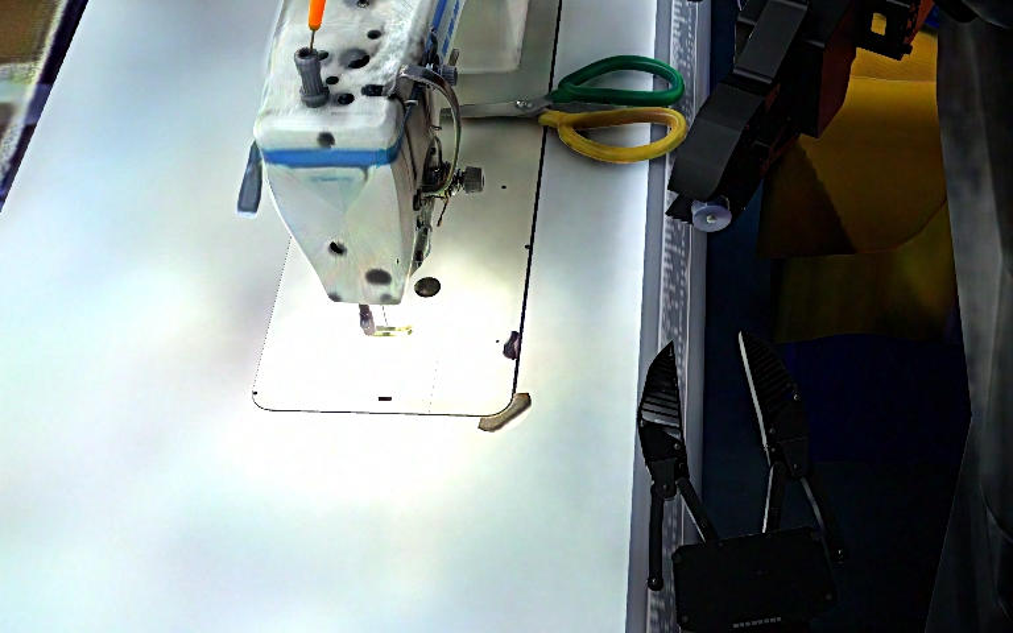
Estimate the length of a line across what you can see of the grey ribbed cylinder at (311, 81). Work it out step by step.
True size ≈ 3.7 cm
Opposite edges: (303, 47), (318, 108)
Apparent size = sqrt((318 - 303)^2 + (108 - 47)^2) = 63 px
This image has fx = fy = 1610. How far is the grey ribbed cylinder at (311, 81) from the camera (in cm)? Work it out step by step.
Depth = focal length * true size / apparent size = 1610 * 3.7 / 63 = 94.6 cm
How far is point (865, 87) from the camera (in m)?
1.437
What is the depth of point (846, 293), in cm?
167.6
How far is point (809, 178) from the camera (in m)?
1.483
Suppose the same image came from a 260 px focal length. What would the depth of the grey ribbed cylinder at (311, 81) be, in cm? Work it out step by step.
Depth = focal length * true size / apparent size = 260 * 3.7 / 63 = 15.3 cm
